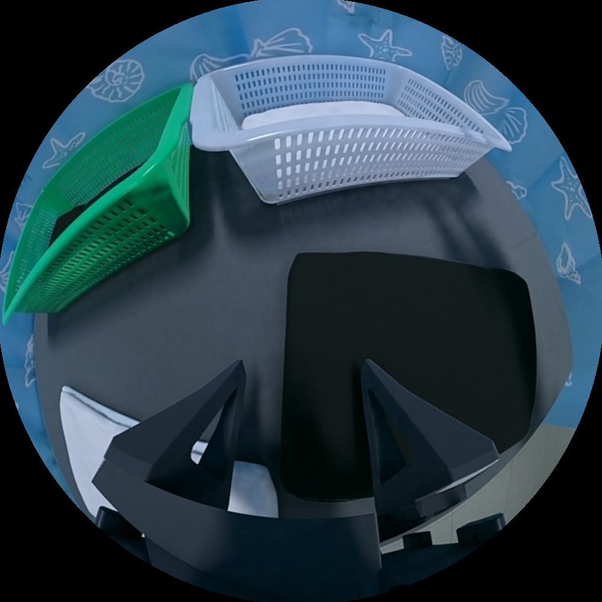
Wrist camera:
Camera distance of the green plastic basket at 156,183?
0.105 m or so.

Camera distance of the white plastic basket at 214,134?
0.088 m or so.

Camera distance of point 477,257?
0.179 m or so.

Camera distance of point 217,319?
0.167 m or so.

